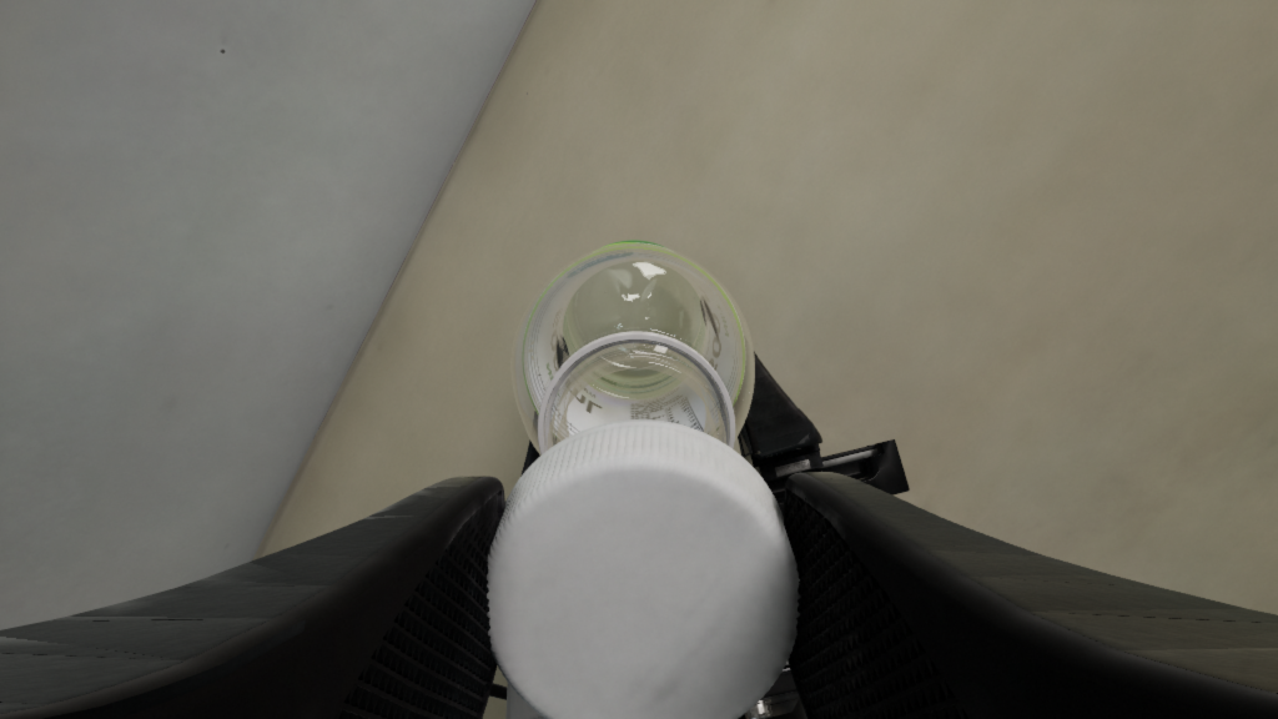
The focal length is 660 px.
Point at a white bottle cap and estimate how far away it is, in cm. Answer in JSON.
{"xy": [640, 591], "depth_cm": 7.9}
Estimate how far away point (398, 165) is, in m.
0.430
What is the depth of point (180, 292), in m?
0.379
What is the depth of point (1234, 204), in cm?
26.3
